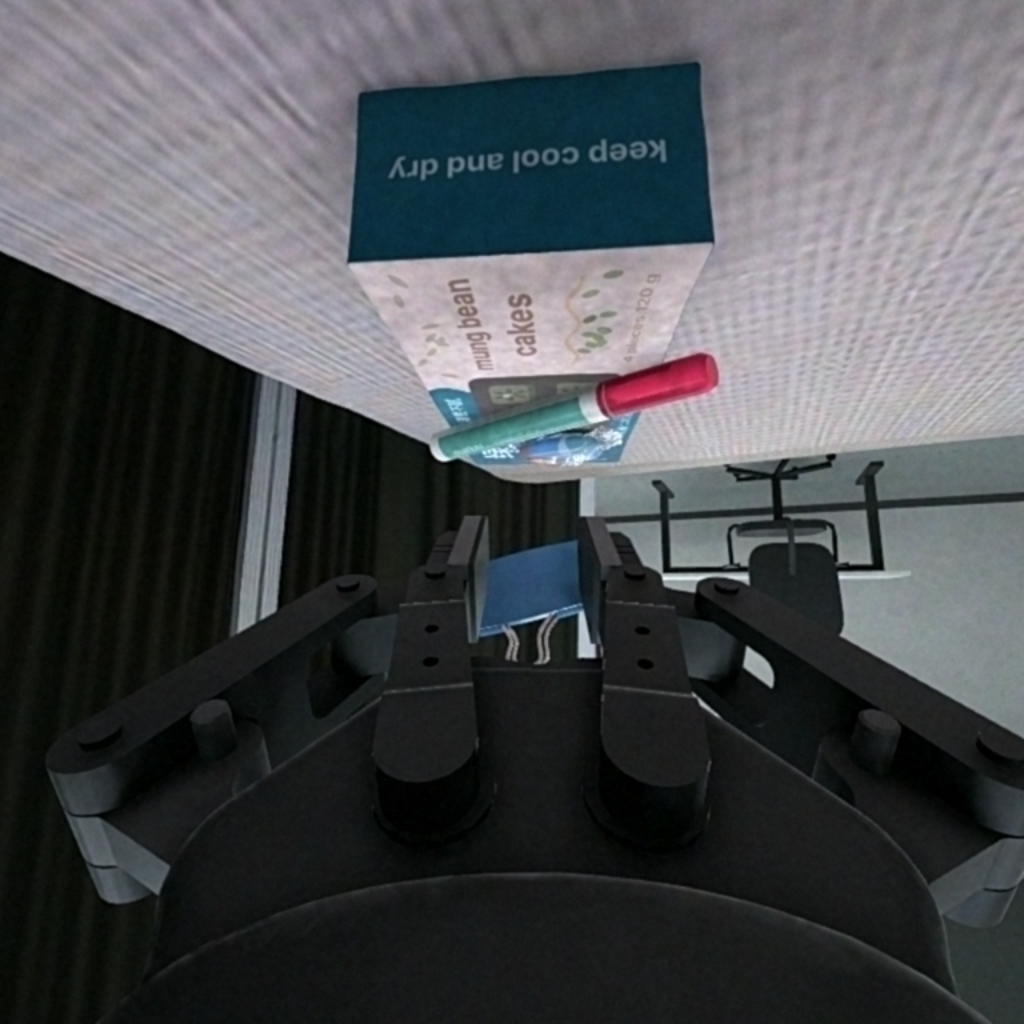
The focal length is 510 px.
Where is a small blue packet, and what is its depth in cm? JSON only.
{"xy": [567, 455], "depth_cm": 26.8}
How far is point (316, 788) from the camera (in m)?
0.063
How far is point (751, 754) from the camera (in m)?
0.067
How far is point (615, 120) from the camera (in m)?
0.132
